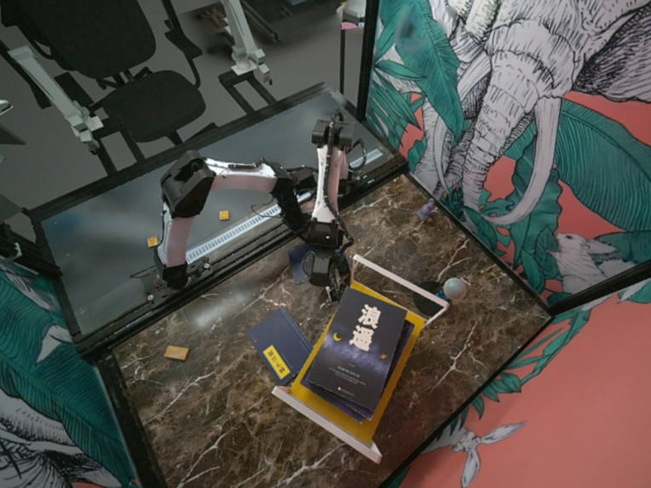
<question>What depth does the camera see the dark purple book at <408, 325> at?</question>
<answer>The dark purple book at <408, 325> sits about 26.0in away.</answer>
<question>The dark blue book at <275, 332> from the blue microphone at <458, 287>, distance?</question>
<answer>roughly 20.6in</answer>
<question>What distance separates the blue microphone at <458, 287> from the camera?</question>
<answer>Its depth is about 27.3in.</answer>
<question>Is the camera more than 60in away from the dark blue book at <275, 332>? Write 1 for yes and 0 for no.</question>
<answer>0</answer>
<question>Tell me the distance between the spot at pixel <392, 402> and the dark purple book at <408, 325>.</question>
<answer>Approximately 11.7in.</answer>
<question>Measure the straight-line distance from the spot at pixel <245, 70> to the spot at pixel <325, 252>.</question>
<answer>Estimated: 42.6in.</answer>
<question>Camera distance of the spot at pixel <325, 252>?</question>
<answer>Looks like 30.8in.</answer>
